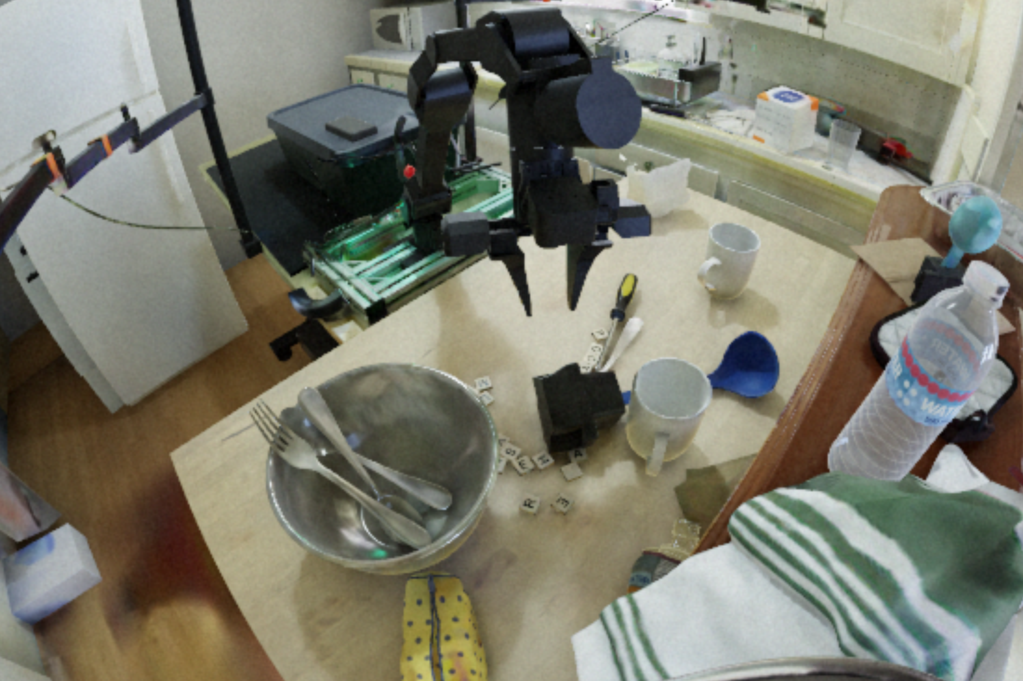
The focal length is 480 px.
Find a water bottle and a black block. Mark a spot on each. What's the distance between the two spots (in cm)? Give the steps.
Water bottle: at (891, 449), depth: about 24.2 cm
Black block: at (583, 393), depth: about 51.1 cm
Difference across the image: about 18.1 cm
Depth difference = 51.1 - 24.2 = 26.9 cm
Straight-line distance = sqrt(difference across the image^2 + depth difference^2) = sqrt(18.1^2 + 26.9^2) = 32.4 cm
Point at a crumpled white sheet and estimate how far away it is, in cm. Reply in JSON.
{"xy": [674, 192], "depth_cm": 88.3}
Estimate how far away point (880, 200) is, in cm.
68.2
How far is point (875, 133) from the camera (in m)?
1.24
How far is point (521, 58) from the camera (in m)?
0.36
